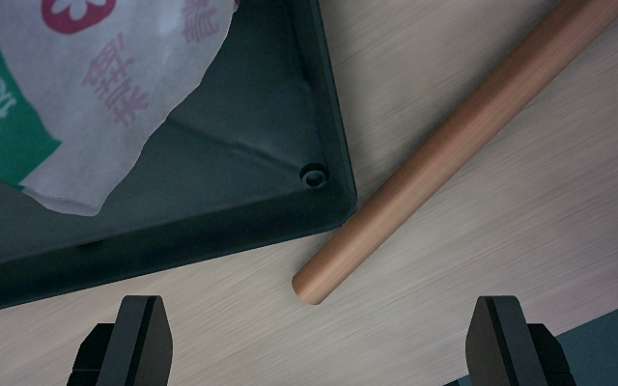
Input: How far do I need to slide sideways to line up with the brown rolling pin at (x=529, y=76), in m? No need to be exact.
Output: 0.10 m to the right
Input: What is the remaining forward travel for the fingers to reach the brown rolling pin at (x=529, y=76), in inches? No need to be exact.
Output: about 6 in
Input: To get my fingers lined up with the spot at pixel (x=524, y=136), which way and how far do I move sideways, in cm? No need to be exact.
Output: 11 cm to the right
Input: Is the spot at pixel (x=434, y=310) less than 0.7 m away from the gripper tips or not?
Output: yep
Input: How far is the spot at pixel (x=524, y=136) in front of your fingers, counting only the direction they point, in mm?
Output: about 185 mm
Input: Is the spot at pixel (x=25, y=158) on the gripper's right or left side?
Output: left
